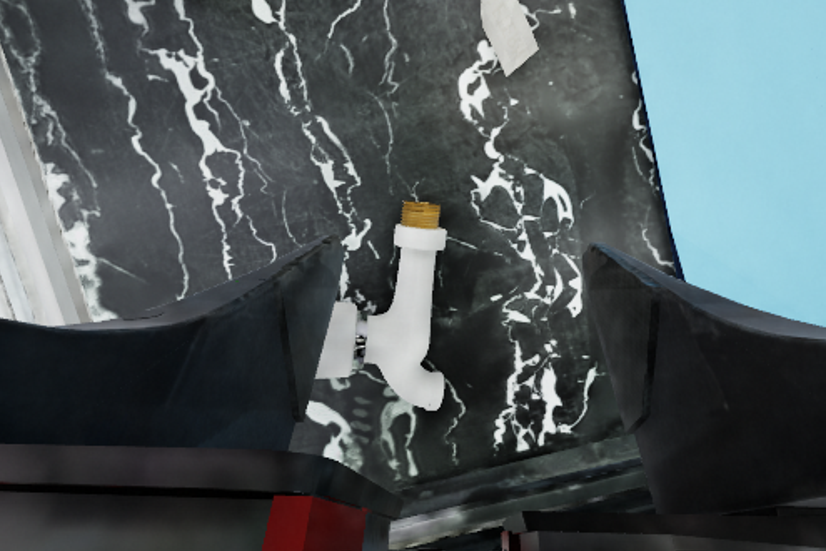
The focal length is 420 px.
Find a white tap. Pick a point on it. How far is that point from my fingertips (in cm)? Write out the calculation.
Where the fingertips would meet: pixel (460, 233), depth: about 14.6 cm
White tap: pixel (406, 329), depth: about 21.8 cm
Ahead = object depth - fingertip depth = 21.8 - 14.6 = 7.2 cm
Right of the fingertips: about -2.6 cm
Down from the fingertips: about 5.3 cm
Total distance = sqrt(ahead^2 + right^2 + down^2) = sqrt(7.2^2 + (-2.6)^2 + 5.3^2) = 9.3 cm
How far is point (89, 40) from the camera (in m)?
0.23
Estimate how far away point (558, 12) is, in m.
0.23
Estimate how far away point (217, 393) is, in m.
0.08
